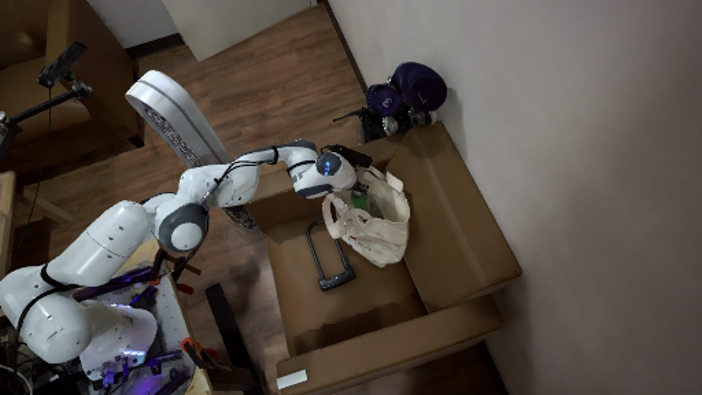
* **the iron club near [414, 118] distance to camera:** 132.1 centimeters
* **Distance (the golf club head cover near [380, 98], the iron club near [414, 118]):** 23.0 centimeters
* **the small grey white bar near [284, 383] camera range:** 113.8 centimeters
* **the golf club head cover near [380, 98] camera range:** 113.2 centimeters
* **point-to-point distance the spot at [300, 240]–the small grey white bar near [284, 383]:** 57.2 centimeters
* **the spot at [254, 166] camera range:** 105.5 centimeters
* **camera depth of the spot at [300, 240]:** 158.1 centimeters
